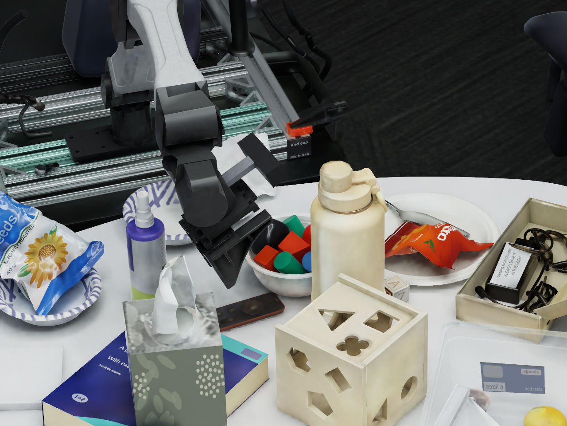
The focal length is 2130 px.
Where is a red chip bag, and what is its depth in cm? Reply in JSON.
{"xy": [440, 238], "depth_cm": 297.4}
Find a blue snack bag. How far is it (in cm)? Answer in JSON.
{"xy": [26, 248], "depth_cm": 293.3}
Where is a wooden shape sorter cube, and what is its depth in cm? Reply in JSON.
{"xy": [401, 378], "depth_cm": 269.6}
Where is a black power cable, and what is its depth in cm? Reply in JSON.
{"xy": [539, 249], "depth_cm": 300.7}
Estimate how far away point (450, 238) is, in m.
2.97
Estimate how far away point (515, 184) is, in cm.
316.3
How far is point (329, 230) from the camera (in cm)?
275.9
